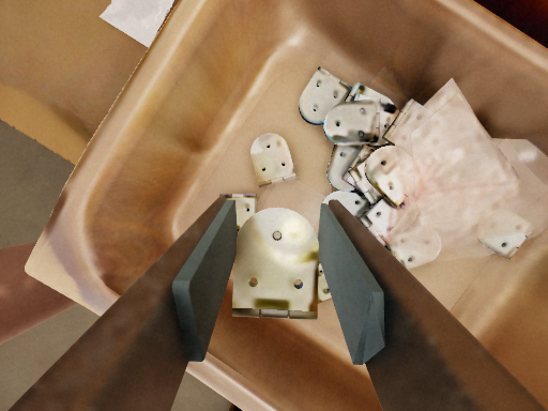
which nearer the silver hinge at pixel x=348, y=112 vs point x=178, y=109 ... point x=178, y=109
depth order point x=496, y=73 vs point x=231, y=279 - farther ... point x=231, y=279
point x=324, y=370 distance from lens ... 15.8 centimeters
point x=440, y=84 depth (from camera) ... 13.7 centimeters
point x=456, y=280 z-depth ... 17.4 centimeters
